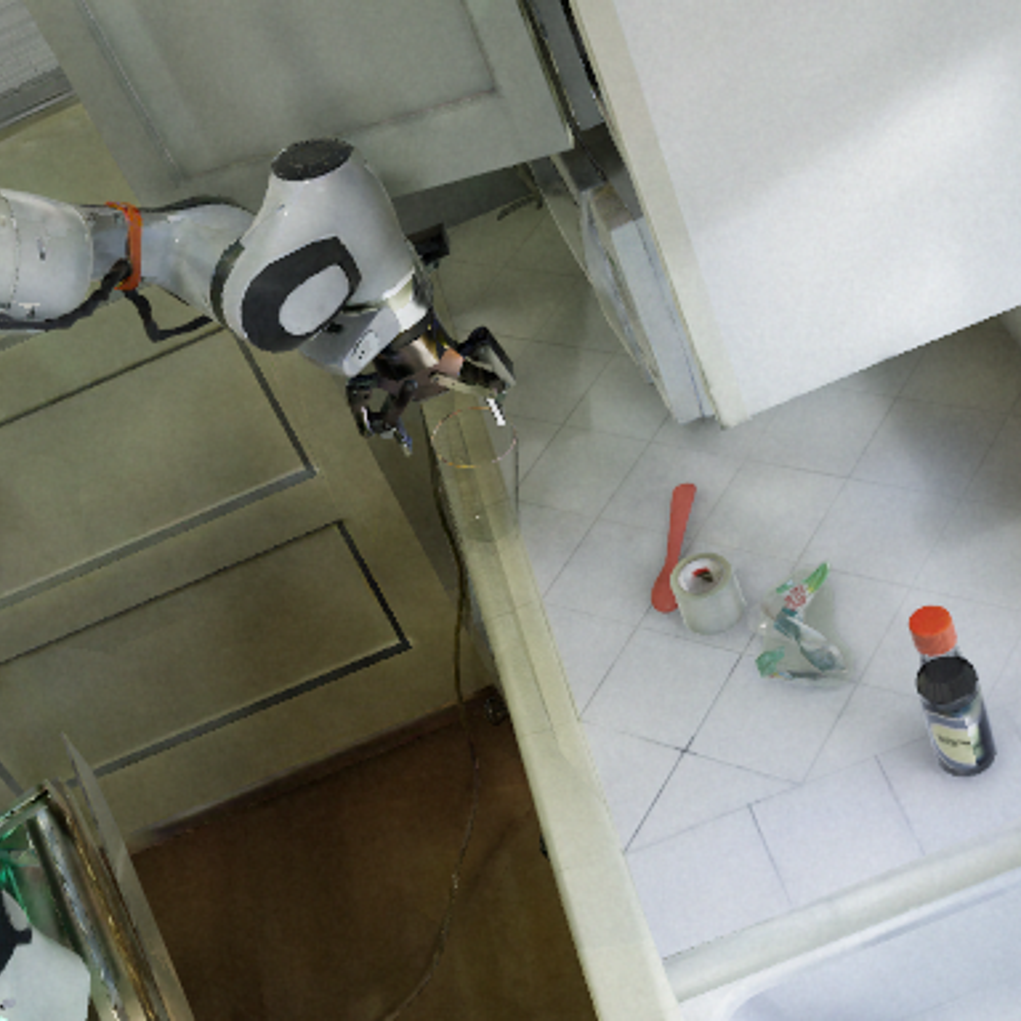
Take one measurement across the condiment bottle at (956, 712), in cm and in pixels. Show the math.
True span: about 4.6 cm
Edge pixels: (925, 721), (985, 704)
Span in pixels = sqrt((985 - 925)^2 + (721 - 704)^2) = 62 px
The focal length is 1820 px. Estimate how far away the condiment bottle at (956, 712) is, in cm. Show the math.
Distance from the camera = focal length * true span / span in pixels = 1820 * 4.6 / 62 = 135.0 cm
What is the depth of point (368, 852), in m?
2.748
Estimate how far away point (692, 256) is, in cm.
116.8
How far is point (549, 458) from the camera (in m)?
1.836
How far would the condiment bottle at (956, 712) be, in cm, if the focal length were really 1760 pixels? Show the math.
Distance from the camera = focal length * true span / span in pixels = 1760 * 4.6 / 62 = 130.6 cm
